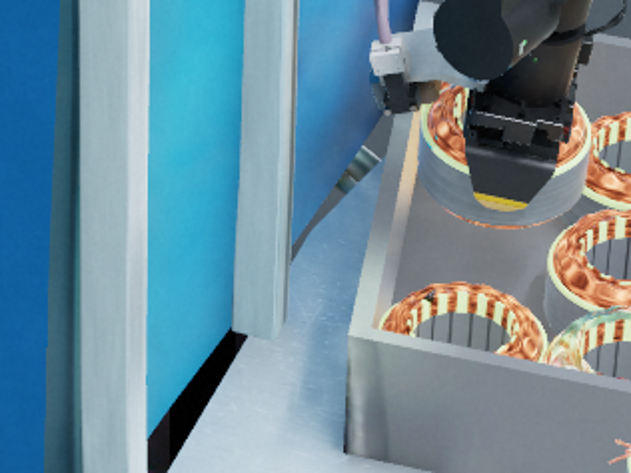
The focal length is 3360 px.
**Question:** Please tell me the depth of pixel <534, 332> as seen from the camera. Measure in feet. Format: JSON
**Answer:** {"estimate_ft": 7.2}

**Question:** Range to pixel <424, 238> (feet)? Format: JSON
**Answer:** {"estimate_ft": 7.7}

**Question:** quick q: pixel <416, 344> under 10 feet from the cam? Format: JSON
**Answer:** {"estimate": true}

